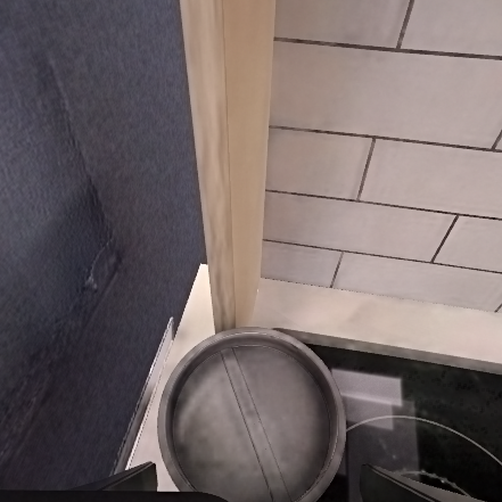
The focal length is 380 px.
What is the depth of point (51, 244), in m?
0.34
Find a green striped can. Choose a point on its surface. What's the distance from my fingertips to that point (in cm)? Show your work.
Where the fingertips would meet: pixel (257, 472), depth ≈ 13.9 cm
Green striped can: pixel (247, 417), depth ≈ 13.9 cm
Ahead = object depth − fingertip depth = 13.9 − 13.9 = 0.0 cm
Right of the fingertips ≈ -0.4 cm
Down from the fingertips ≈ -2.0 cm
Distance = √(ahead² + right² + down²) = √(0.0² + (-0.4)² + (-2.0)²) = 2.0 cm
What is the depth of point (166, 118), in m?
0.56
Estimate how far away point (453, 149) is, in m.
0.17
